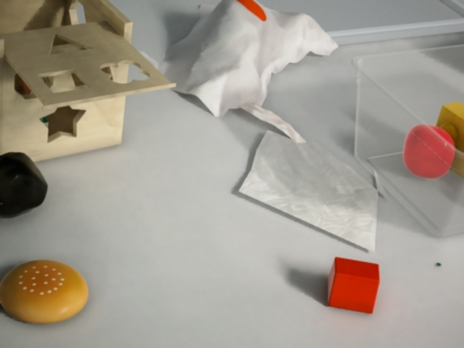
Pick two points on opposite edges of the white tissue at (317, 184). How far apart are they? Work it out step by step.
True size ≈ 14.3 cm
Endpoints: (255, 156), (377, 211)
Apparent size = √((377 − 255)² + (211 − 156)²) = 134 px
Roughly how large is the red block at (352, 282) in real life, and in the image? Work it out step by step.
True size ≈ 4.4 cm
Endpoints: (348, 309), (357, 260)
Apparent size = √((357 − 348)² + (309 − 260)²) = 50 px
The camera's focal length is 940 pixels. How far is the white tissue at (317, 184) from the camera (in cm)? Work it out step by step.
Distance from the camera = focal length × true size / apparent size = 940 × 14.3 / 134 = 100.3 cm
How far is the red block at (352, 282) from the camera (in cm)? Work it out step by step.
Distance from the camera = focal length × true size / apparent size = 940 × 4.4 / 50 = 82.7 cm
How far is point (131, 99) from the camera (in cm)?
107.4
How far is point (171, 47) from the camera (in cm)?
119.4
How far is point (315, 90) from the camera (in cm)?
115.7
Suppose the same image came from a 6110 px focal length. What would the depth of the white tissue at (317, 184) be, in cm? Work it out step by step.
Distance from the camera = focal length × true size / apparent size = 6110 × 14.3 / 134 = 652.0 cm
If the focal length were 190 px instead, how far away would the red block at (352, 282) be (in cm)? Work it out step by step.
Distance from the camera = focal length × true size / apparent size = 190 × 4.4 / 50 = 16.7 cm
